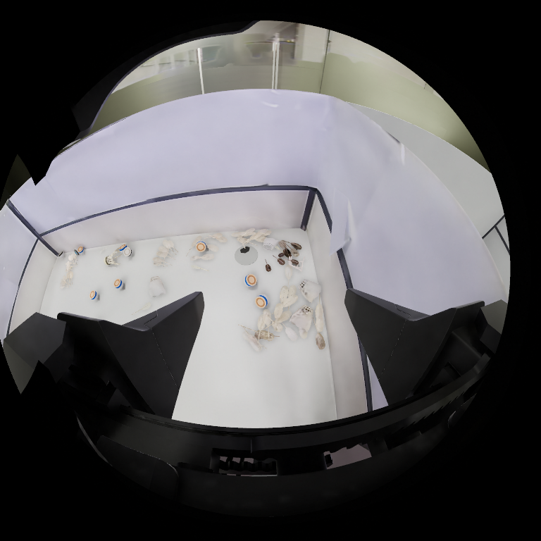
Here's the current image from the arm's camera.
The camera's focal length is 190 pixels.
Prompt: Fingertips to the plastic skirt at (306, 315): how far?
Response: ~278 millimeters

Prompt: Report the depth value at the surface at (149, 115).
Response: ~200 millimeters

Prompt: What advance is still needed to bring the fingertips level with the surface at (331, 336)?
Response: ~177 millimeters

Prompt: Where along the depth axis is the surface at (275, 171), counting from the camera?
Response: ~354 millimeters

Prompt: How big is the sideways gap from the hand to the surface at (331, 336), and which way?
Response: right by 124 millimeters

Prompt: Using the camera on my hand, how far up or down is the surface at (275, 171) from where I point?
Response: up by 119 millimeters

Prompt: Lining up with the surface at (149, 115) — what's the left/right and up/down move for the gripper?
Response: left by 197 millimeters, then up by 228 millimeters

